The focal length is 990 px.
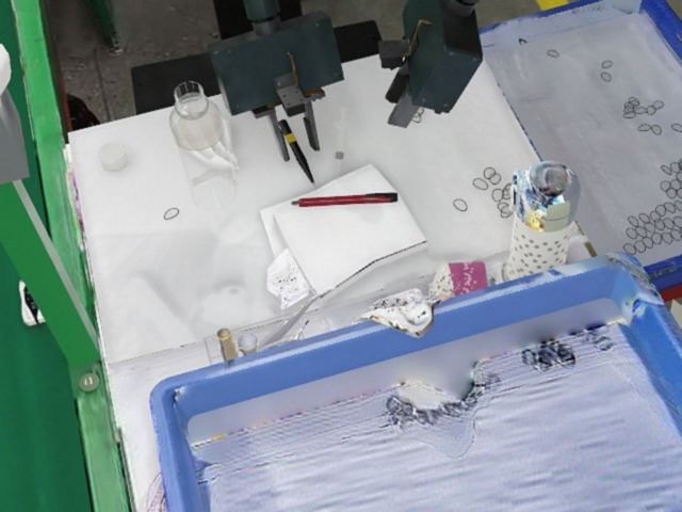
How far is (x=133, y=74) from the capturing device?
2127 millimetres

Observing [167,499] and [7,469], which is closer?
[167,499]

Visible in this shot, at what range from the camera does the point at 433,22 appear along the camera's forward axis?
103.8 centimetres

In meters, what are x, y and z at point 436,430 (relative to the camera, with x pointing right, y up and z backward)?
(0.100, -0.183, -1.036)

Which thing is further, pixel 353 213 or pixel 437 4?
pixel 353 213

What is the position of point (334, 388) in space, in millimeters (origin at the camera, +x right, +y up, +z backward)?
(-8, -144, -1073)

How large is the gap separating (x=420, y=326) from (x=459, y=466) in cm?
14.9

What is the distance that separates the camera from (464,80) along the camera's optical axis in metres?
1.028

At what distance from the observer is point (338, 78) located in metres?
1.245

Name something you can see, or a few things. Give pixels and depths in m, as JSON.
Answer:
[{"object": "clear plastic bottle", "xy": [212, 152], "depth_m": 1.171}, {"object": "white scrap", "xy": [290, 284], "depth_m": 1.152}, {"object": "white rectangular slab", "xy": [331, 261], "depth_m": 1.163}]

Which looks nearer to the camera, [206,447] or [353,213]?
[206,447]

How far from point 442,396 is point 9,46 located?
2.968ft

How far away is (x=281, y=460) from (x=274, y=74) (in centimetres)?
47.6

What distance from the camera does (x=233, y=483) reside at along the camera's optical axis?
101.5 centimetres

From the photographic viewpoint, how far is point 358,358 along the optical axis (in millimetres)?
1075

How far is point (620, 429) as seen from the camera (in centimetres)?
102.5

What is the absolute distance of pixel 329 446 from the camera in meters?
1.033

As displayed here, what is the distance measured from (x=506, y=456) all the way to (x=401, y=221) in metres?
0.319
